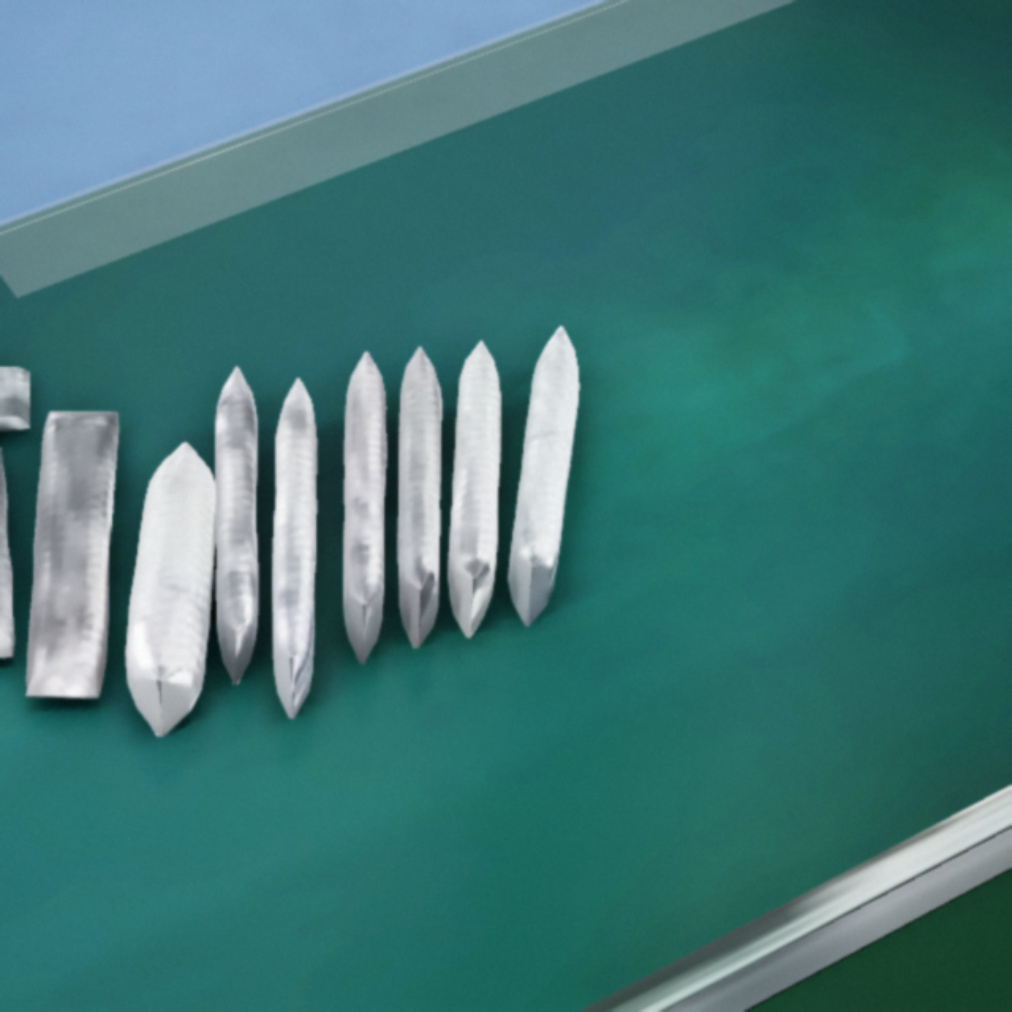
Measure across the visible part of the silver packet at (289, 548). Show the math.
Actual size: about 1.1 cm
Opposite edges: (273, 548), (315, 549)
Apparent size = sqrt((315 - 273)^2 + (549 - 548)^2) = 42 px
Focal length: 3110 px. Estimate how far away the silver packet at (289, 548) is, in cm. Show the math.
Distance = focal length * actual size / apparent size = 3110 * 1.1 / 42 = 81.5 cm
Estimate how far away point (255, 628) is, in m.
0.833
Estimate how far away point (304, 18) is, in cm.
216.5
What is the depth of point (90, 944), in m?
0.777
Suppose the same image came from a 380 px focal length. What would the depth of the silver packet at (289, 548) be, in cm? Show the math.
Distance = focal length * actual size / apparent size = 380 * 1.1 / 42 = 10.0 cm
